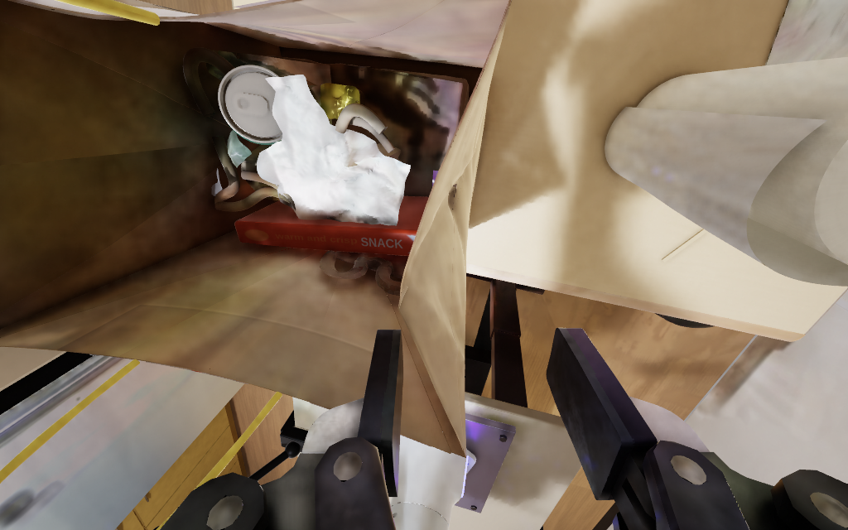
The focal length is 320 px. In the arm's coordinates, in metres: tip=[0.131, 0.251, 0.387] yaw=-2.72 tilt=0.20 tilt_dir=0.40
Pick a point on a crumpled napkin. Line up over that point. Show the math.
Crumpled napkin: at (369, 184)
Going straight down, the gripper lands at: (491, 154)
Gap right in the image ≈ -0.098 m
Gap up in the image ≈ 0.007 m (as if seen from straight overhead; perspective puts the point's pixel below the landing spot)
Image right, in the arm's axes = (cos(yaw), sin(yaw)) = (cos(-2.72), sin(-2.72)) = (-0.912, -0.409)
Image up, in the arm's axes = (-sin(yaw), cos(yaw)) = (0.409, -0.912)
Move = gap right × image right + gap up × image up = -0.098 × (-0.912, -0.409) + 0.007 × (0.409, -0.912) = (0.092, 0.034) m
Target = tip + move = (0.131, 0.251) + (0.092, 0.034) = (0.223, 0.285) m
Length of the move = √(0.092² + 0.034²) = 0.098 m
Lined up to begin with (within 0.02 m)? 0.098 ≥ 0.02, so no
